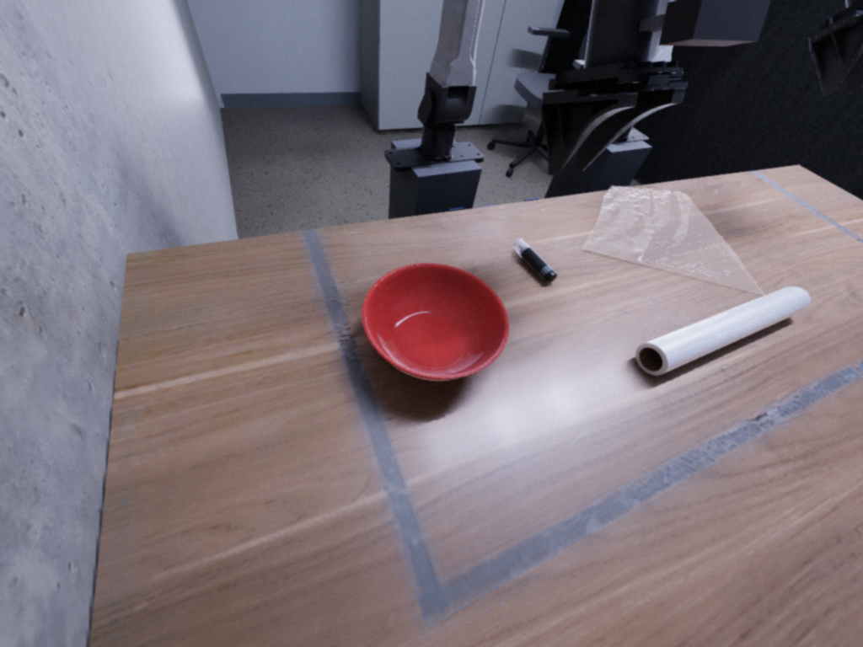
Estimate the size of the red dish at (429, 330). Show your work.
Physical size: about 16.1 cm
Edges: (362, 321), (508, 321)
Apparent size = 508 - 362 = 146 px
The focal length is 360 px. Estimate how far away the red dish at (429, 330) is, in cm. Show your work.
Distance from the camera = focal length * physical size / apparent size = 360 * 16.1 / 146 = 39.7 cm
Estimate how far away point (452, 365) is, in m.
0.411
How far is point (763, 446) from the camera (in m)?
0.405
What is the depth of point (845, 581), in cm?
32.9
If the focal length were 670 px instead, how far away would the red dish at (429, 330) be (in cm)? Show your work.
Distance from the camera = focal length * physical size / apparent size = 670 * 16.1 / 146 = 73.9 cm
